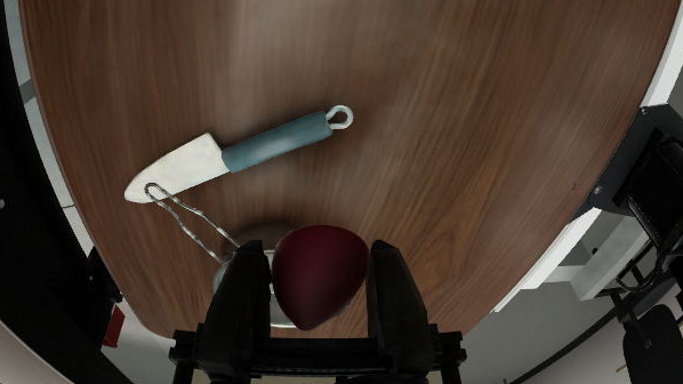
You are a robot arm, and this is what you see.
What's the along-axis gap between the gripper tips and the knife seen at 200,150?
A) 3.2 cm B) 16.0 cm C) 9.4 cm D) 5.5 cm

D

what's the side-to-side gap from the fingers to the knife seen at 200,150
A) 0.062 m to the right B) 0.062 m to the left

B

